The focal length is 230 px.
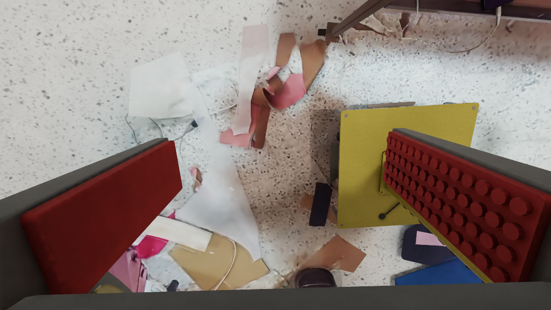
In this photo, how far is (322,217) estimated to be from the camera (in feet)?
4.234

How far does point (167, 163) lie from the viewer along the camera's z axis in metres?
0.086

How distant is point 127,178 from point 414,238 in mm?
1536

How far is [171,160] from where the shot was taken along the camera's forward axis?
9.0 cm

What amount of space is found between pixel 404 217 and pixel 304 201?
1.584 feet

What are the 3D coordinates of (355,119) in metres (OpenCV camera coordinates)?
(0.292, -0.128, 0.838)

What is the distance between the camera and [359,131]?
0.852 meters

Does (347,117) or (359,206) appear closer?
(347,117)

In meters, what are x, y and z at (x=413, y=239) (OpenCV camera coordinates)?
(0.769, 0.472, 1.285)

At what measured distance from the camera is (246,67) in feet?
3.386

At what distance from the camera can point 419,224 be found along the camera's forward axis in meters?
1.271

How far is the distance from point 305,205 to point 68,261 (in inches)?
50.05

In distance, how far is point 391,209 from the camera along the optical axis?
3.115 ft

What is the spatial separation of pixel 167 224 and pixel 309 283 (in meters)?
0.837

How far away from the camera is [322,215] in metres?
1.285

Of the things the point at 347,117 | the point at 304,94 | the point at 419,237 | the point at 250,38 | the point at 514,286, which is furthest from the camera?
the point at 419,237

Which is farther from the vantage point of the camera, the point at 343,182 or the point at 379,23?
the point at 379,23
